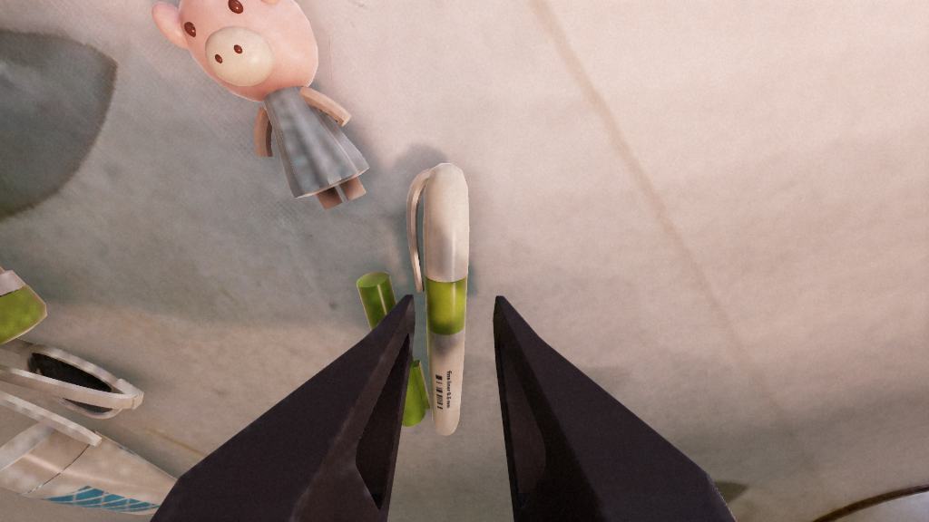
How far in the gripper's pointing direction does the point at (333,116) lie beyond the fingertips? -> Around 8 mm forward.
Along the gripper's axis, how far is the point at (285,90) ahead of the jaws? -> Approx. 9 mm.
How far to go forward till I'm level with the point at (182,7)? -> 5 mm in the pointing direction.
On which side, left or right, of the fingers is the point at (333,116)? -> I'm going with left.
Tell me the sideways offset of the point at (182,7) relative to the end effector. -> Best guess: 60 mm to the left.
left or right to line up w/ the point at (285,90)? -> Left for the point at (285,90).
